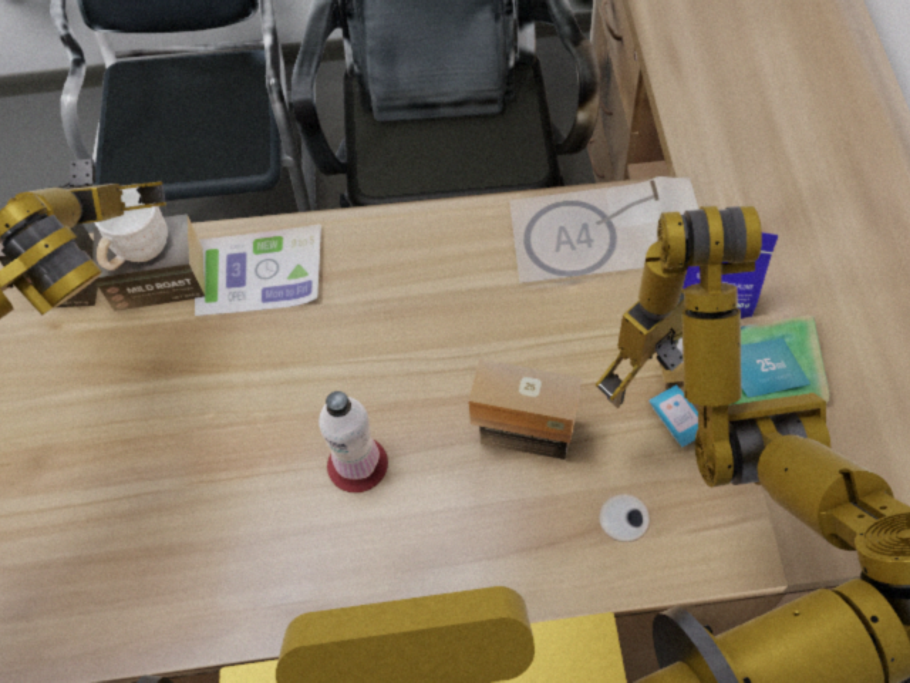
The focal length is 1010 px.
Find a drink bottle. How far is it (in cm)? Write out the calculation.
Location: (360, 446)
Opposite edges: (329, 447), (370, 432)
Size in pixels = √((370 − 329)² + (447 − 432)²) = 44 px
True size ≈ 6.0 cm
Distance = focal length × true size / size in pixels = 1010 × 6.0 / 44 = 137.7 cm
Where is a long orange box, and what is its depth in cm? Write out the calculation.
Location: (495, 387)
Opposite edges: (470, 390), (575, 410)
Size in pixels = √((575 − 470)² + (410 − 390)²) = 107 px
True size ≈ 15.2 cm
Distance = focal length × true size / size in pixels = 1010 × 15.2 / 107 = 143.5 cm
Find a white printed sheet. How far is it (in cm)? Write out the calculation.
Location: (279, 275)
Opposite edges: (204, 276), (319, 263)
Size in pixels = √((319 − 204)² + (276 − 263)²) = 116 px
True size ≈ 19.3 cm
Distance = focal length × true size / size in pixels = 1010 × 19.3 / 116 = 168.0 cm
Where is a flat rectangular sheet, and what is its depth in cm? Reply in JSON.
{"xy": [580, 218], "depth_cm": 177.7}
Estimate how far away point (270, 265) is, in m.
1.717
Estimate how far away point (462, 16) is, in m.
2.162
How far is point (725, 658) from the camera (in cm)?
81.9
